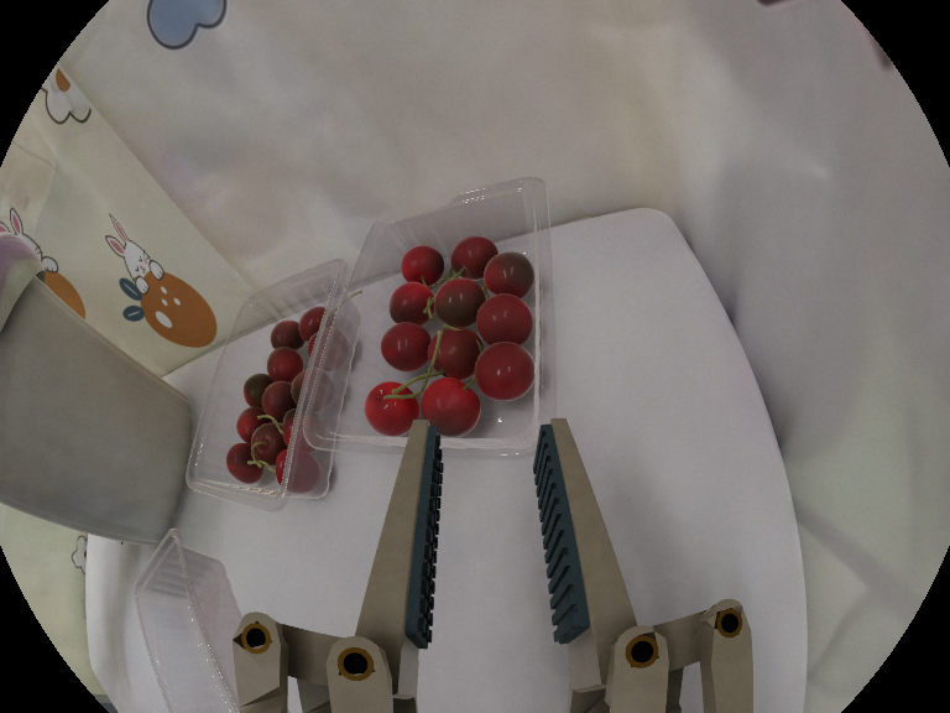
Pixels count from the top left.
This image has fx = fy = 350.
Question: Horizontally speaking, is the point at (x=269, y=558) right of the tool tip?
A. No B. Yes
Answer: A.

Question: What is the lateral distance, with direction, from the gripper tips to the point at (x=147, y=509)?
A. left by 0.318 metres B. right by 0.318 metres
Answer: A.

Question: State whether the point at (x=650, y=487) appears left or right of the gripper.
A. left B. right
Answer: B.

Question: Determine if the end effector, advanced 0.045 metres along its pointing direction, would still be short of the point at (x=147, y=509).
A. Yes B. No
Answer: B.

